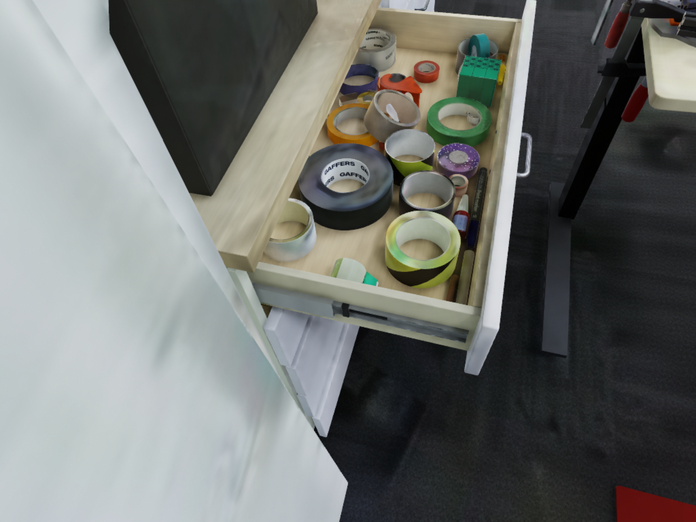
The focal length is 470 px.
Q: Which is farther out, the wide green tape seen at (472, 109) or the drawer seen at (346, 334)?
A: drawer
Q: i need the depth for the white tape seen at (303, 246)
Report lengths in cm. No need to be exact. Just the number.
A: 72
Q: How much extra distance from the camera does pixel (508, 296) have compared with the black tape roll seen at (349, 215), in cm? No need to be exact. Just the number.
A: 76
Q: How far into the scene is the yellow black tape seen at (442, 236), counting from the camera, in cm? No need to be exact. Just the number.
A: 71
